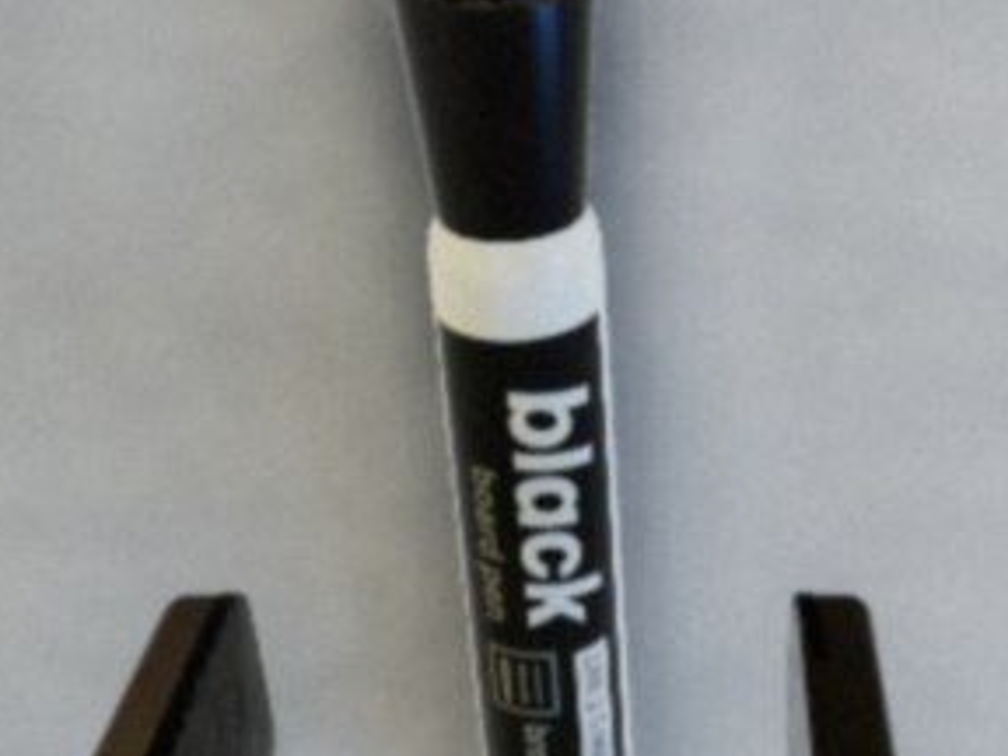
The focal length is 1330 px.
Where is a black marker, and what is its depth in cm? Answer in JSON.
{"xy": [495, 376], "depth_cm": 13.0}
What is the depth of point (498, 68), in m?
0.114
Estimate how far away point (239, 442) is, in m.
0.156
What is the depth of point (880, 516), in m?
0.160
